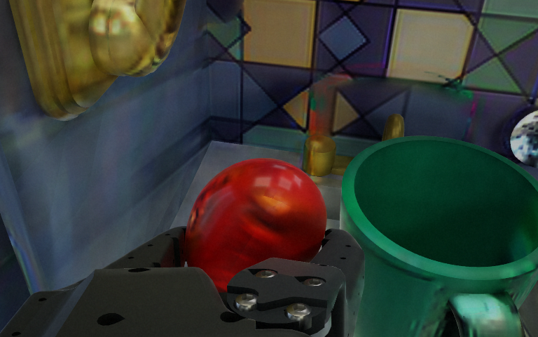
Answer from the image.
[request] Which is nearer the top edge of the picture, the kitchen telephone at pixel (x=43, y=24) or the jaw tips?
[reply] The kitchen telephone at pixel (x=43, y=24).
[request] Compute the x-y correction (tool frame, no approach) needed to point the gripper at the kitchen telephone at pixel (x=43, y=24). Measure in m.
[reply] 0.063 meters to the left and 0.069 meters up.
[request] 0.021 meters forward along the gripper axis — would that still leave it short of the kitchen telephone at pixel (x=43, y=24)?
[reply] no
